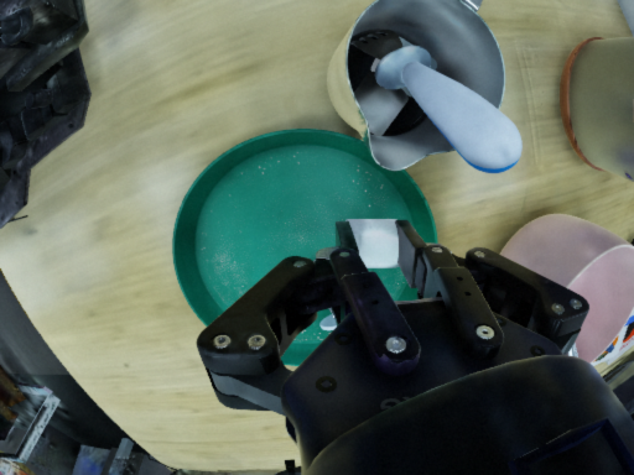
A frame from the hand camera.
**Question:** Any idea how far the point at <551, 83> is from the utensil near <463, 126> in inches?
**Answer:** 6.8

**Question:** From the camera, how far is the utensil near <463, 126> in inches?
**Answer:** 3.7

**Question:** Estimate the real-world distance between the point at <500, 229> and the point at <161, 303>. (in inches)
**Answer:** 11.5

